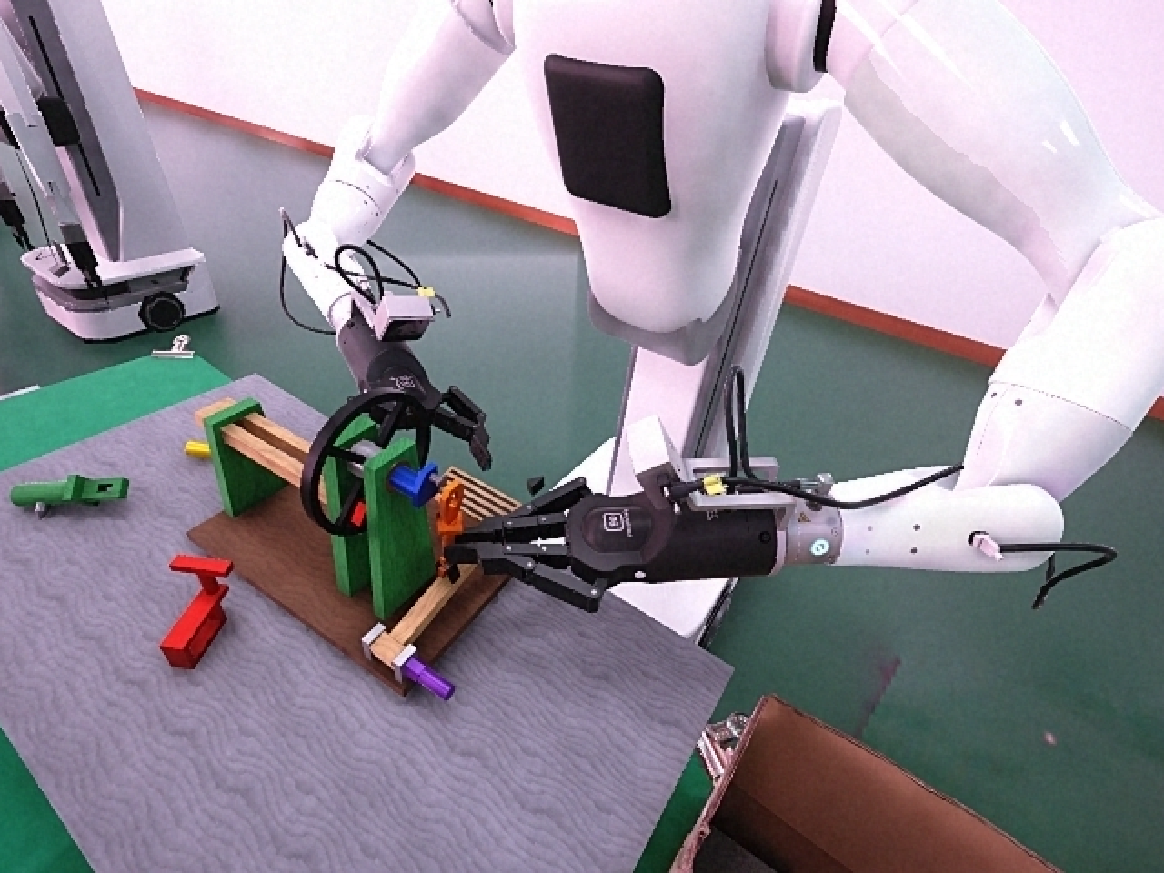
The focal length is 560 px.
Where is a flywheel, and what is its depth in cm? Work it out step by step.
Pixel: (337, 528)
Opposite edges: (309, 517), (416, 399)
Apparent span = √((416 − 309)² + (517 − 399)²) = 159 px
True span ≈ 11.2 cm
Depth = focal length × true span / apparent span = 560 × 11.2 / 159 = 39.4 cm
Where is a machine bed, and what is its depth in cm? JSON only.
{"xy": [237, 435], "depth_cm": 49.2}
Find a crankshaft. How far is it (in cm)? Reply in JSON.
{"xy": [430, 477], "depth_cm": 39.7}
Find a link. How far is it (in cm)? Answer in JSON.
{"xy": [453, 511], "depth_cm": 40.8}
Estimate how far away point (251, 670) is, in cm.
43.9
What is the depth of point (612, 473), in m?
1.31
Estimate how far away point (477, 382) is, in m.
2.37
